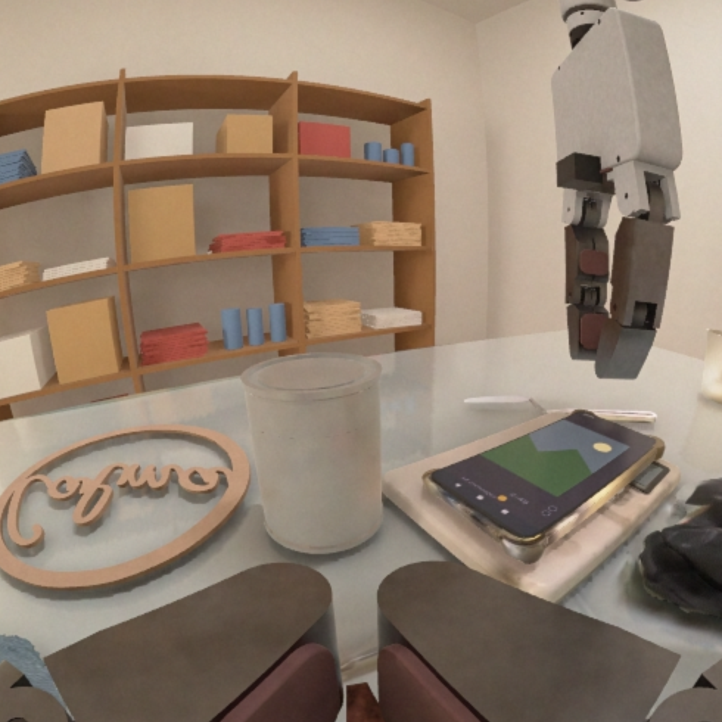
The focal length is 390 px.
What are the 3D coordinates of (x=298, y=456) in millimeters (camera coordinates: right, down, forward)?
(-26, 39, 158)

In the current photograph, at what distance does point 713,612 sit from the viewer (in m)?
0.094

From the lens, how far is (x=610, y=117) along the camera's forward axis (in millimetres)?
206

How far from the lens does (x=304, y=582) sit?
0.064m

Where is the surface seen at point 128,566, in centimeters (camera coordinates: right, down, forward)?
(-11.4, 9.7, 14.9)

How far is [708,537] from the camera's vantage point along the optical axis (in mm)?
117

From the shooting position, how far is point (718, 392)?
31.8cm

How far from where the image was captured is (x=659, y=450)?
0.202 meters

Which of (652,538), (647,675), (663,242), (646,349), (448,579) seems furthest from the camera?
(646,349)

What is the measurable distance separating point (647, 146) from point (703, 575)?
24.5cm

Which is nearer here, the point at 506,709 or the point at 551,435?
the point at 506,709

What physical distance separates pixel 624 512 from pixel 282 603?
0.197 m

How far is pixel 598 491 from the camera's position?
0.558ft

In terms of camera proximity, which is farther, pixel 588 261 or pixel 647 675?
pixel 588 261

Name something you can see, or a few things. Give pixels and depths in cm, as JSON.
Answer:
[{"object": "phone", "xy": [495, 484], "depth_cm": 18.7}, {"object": "wooden sign", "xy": [240, 488], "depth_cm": 22.2}]

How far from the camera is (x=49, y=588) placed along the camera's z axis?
0.125 metres

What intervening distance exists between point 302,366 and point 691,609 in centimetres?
21.9

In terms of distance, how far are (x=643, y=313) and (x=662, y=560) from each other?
17.8cm
